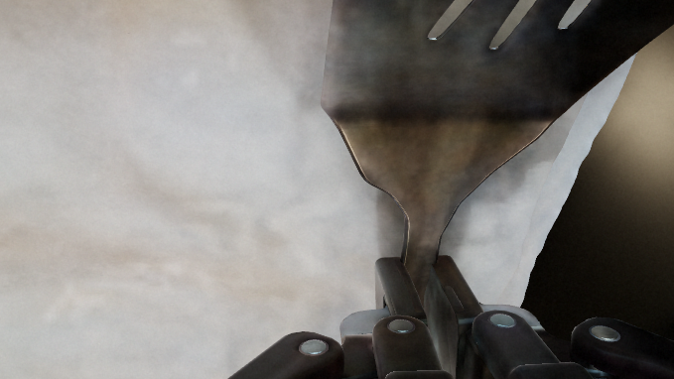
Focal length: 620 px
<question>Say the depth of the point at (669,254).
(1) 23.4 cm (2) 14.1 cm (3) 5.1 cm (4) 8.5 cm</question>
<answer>(1)</answer>
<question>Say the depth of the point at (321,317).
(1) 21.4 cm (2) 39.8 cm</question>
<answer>(1)</answer>
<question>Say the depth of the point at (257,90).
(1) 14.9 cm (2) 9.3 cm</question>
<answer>(1)</answer>
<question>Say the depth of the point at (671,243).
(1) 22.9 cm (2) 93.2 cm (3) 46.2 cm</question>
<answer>(1)</answer>
